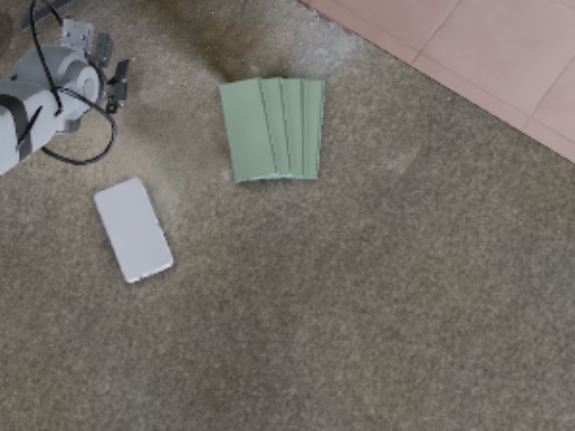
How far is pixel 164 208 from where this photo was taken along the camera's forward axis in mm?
1636

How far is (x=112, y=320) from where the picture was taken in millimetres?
1579

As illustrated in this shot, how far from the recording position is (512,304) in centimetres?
153.9

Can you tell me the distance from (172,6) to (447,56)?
0.936 m

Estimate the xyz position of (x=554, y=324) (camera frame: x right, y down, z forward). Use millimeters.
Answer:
(372, 151, 1524)

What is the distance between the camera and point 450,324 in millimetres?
1536

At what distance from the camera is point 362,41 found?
1.714m

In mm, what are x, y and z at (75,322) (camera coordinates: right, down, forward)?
(-301, 152, 1582)

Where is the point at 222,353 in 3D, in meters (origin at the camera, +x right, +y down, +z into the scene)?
(-0.091, 0.192, 1.548)

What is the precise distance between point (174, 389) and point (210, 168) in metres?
0.336

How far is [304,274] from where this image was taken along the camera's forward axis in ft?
5.186

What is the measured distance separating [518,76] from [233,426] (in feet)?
4.254

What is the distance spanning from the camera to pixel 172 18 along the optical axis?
175.6 centimetres

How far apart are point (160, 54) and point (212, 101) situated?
11.8cm

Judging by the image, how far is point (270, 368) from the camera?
1534mm

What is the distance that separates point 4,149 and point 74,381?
45.3cm

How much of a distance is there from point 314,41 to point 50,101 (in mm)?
554

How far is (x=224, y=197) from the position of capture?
1.635 meters
